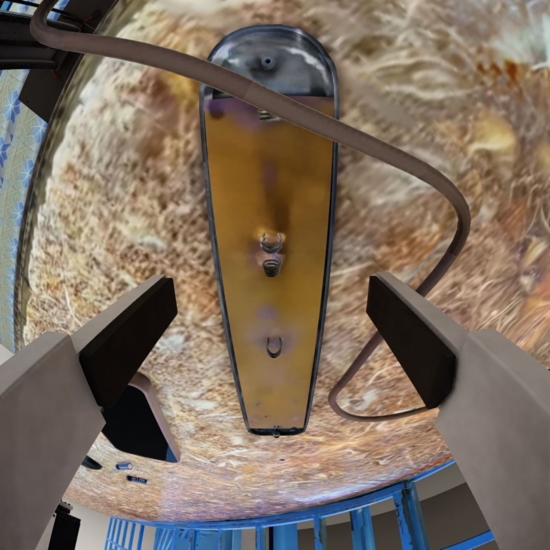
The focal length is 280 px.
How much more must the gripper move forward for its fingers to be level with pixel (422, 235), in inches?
1.1 inches.
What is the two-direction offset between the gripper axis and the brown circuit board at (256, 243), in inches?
0.2 inches left and 0.5 inches up.
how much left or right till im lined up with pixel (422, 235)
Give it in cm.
6.4 centimeters right.
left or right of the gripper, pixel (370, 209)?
Right.
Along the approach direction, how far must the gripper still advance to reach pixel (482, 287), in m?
0.037 meters.
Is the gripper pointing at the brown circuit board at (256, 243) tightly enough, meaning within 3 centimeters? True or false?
True.
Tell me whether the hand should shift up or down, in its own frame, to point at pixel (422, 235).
Up.
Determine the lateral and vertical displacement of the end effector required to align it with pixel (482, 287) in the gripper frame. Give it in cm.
11.5 centimeters right and 1.2 centimeters down.
